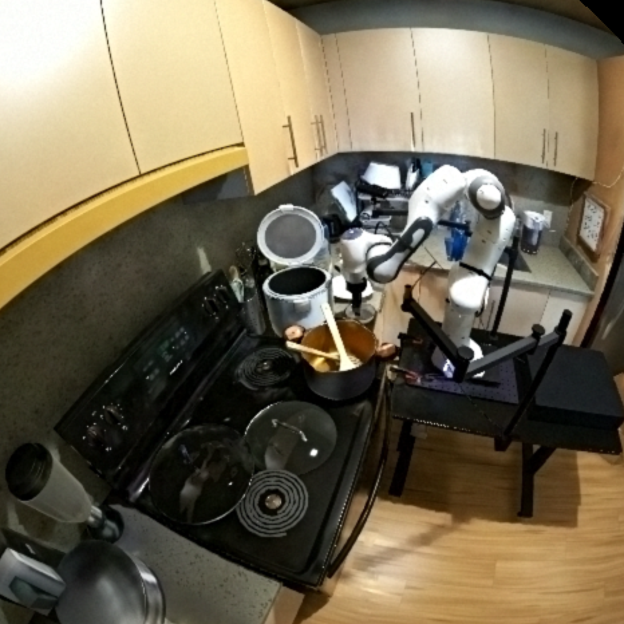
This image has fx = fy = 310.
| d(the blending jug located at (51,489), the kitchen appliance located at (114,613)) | 0.320 meters |
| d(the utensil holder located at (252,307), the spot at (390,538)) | 1.292 meters |
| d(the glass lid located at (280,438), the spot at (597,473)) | 2.048 meters |
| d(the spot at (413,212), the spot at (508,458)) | 1.558 meters |
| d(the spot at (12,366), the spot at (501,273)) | 2.045 meters |
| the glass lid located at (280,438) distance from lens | 0.773 meters |
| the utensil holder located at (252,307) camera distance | 1.184 meters |
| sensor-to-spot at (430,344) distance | 1.240 meters |
